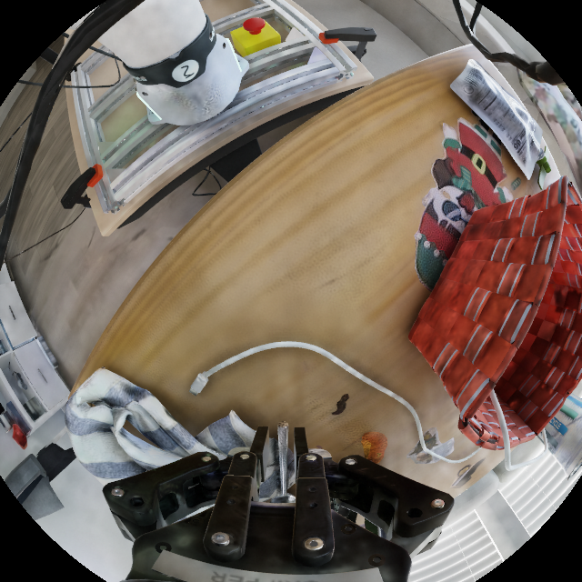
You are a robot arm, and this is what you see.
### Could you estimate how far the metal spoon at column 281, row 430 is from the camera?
roughly 142 millimeters

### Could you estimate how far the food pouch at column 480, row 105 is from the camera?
roughly 105 millimeters

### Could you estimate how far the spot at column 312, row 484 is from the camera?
roughly 68 millimeters

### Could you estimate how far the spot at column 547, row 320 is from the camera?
roughly 115 millimeters

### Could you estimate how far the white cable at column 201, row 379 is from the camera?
roughly 149 millimeters

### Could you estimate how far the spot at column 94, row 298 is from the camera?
roughly 1098 millimeters

